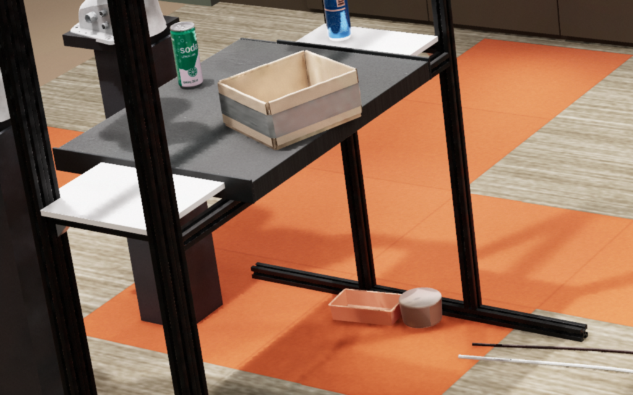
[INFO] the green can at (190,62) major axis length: 14 centimetres
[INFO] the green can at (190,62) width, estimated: 5 centimetres
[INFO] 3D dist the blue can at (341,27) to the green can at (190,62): 38 centimetres
